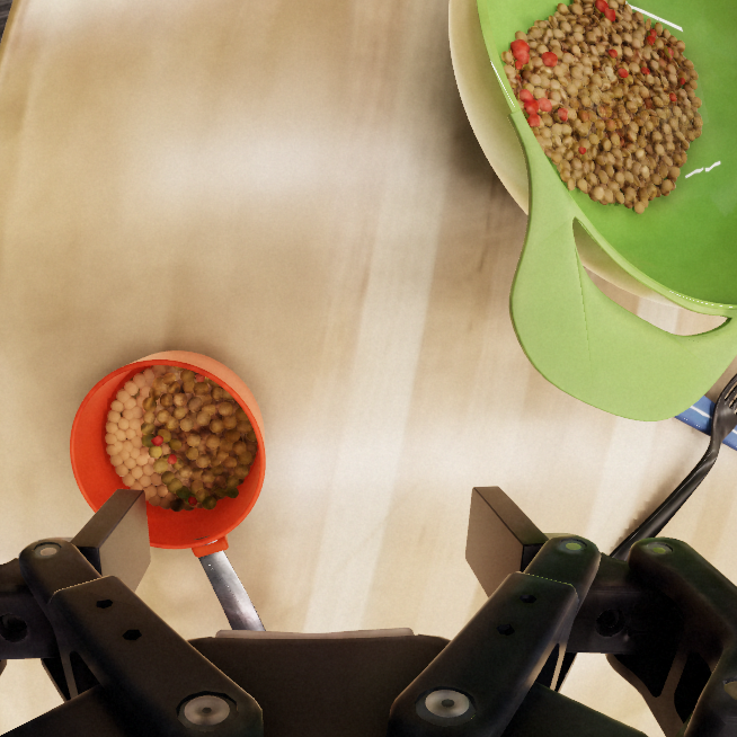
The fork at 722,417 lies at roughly 26 cm from the camera.
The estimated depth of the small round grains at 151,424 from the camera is 21 cm.
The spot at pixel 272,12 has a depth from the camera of 21 cm.
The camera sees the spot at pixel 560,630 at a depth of 7 cm.
